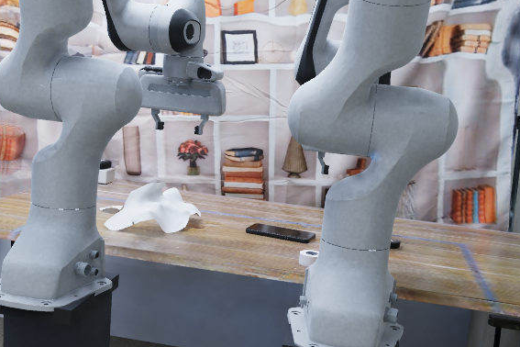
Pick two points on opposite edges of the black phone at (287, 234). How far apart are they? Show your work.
Actual size ≈ 17.3 cm
Opposite edges: (247, 227), (313, 239)
Apparent size = √((313 − 247)² + (239 − 227)²) = 67 px
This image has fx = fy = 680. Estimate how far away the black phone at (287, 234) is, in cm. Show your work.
Depth = focal length × actual size ÷ apparent size = 680 × 17.3 ÷ 67 = 175.6 cm
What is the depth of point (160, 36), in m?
1.341
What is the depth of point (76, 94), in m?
1.062
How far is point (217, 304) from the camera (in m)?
3.017
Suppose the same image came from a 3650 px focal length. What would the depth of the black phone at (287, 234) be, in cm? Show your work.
Depth = focal length × actual size ÷ apparent size = 3650 × 17.3 ÷ 67 = 942.5 cm
